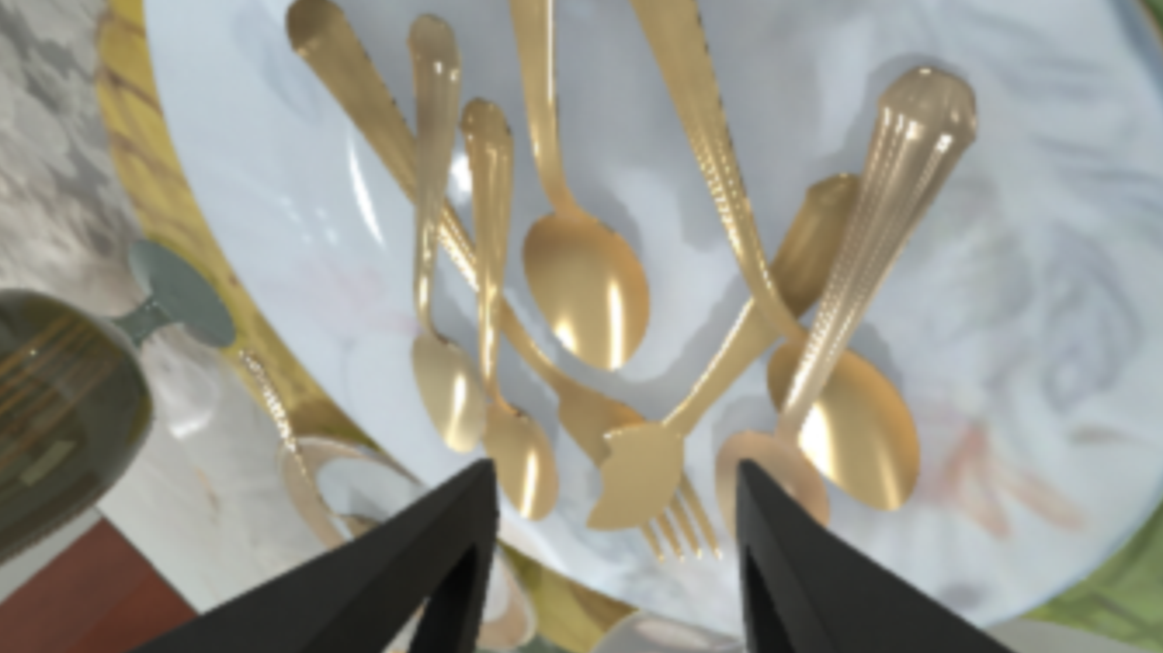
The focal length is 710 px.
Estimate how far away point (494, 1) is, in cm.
15.6
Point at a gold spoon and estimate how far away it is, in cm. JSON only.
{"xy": [598, 290], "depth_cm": 19.0}
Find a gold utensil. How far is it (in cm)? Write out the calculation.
Pixel: (328, 50)
Edges: (295, 2), (416, 157)
Apparent span = √((416 − 295)² + (157 − 2)²) = 197 px
True span ≈ 4.5 cm
Depth = focal length × true span / apparent span = 710 × 4.5 / 197 = 16.2 cm
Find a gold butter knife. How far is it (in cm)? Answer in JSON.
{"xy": [657, 456], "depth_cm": 20.2}
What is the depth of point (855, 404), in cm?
17.3
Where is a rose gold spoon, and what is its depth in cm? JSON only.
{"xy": [907, 123], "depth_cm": 11.9}
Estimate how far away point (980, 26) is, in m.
0.107
